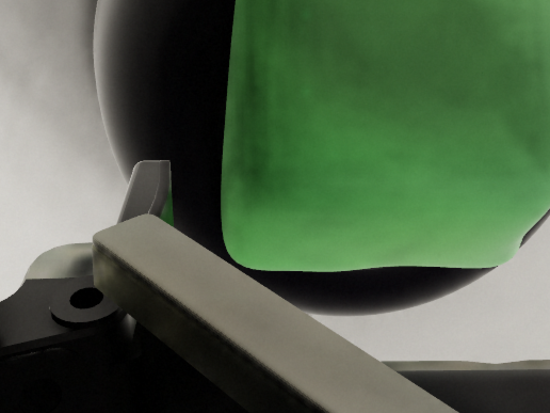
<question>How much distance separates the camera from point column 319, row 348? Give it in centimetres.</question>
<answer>8.7 cm.</answer>
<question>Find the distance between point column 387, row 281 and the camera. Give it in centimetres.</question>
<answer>25.9 cm.</answer>
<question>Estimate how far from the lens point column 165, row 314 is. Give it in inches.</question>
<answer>3.8 in.</answer>
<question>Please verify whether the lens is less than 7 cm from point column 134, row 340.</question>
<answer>No.</answer>
